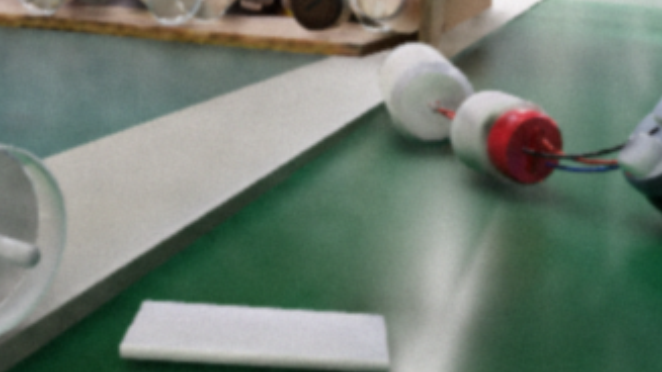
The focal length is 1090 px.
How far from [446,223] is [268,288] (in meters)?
0.051

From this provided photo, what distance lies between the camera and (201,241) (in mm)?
174

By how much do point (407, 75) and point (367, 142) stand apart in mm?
20

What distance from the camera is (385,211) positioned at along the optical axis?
0.200 metres

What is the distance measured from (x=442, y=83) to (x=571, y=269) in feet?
0.301

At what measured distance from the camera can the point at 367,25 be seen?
0.472m

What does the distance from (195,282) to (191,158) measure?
2.58 inches

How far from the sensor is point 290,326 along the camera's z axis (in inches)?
5.19

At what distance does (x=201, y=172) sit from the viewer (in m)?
0.205

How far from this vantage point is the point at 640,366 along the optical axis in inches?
5.26

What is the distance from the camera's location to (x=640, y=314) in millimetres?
153

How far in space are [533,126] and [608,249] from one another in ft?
0.125

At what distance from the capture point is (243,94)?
30.4 cm

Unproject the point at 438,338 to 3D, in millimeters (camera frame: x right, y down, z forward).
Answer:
(14, 19, 139)

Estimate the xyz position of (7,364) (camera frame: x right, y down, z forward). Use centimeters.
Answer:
(-3.5, 1.9, 12.1)

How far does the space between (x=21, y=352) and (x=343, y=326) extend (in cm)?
3.7

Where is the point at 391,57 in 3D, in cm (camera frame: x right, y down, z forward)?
(1.7, -3.5, 29.4)

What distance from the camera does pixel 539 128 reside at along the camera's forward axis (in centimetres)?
21.4
